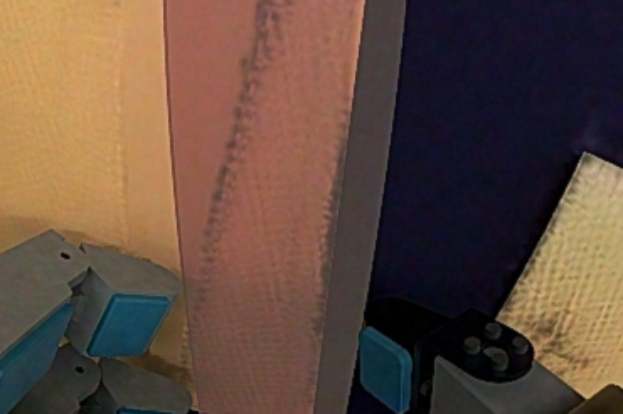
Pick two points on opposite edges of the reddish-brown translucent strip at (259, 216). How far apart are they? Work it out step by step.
Real size ≈ 5.4 cm
Edge pixels: (175, 216), (380, 216)
Apparent size = 380 - 175 = 205 px
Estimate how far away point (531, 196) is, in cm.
12.7
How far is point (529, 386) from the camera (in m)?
0.097
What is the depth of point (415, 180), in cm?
13.1
